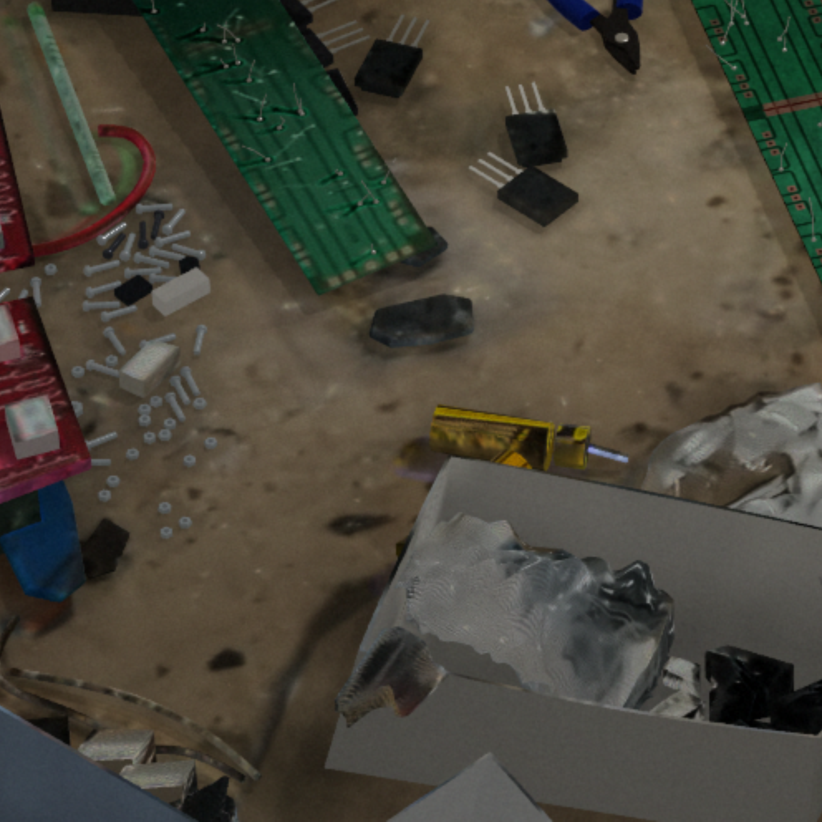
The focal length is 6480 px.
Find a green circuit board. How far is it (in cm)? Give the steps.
Position in the image: (294, 96)
Endpoints: (179, 74), (283, 8)
Size in pixels = √((283 - 179)² + (74 - 8)²) = 123 px
Real size ≈ 5.3 cm
Distance = focal length · real size / size in pixels = 6480 · 5.3 / 123 = 279.2 cm
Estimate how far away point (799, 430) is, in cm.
248.0
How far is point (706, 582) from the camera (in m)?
2.403
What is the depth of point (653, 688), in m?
2.389
